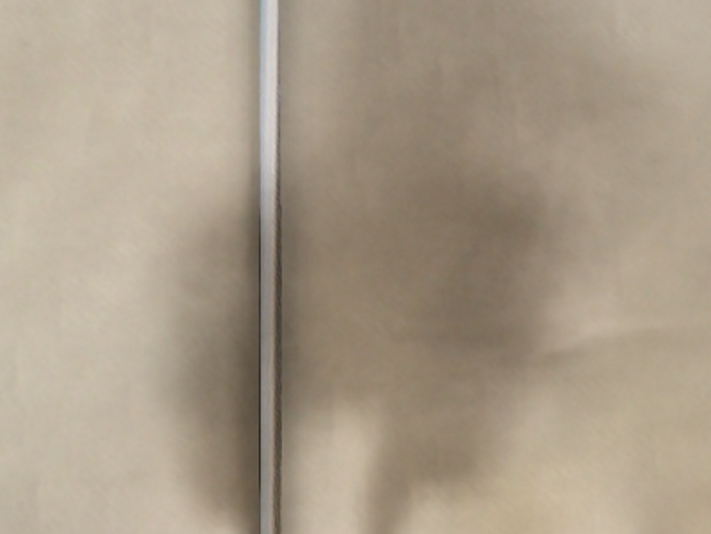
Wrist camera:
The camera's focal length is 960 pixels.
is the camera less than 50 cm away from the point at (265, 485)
Yes
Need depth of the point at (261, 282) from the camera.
22.9 cm
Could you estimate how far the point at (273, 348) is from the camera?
22.8 cm
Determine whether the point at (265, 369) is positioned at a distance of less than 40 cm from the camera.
Yes
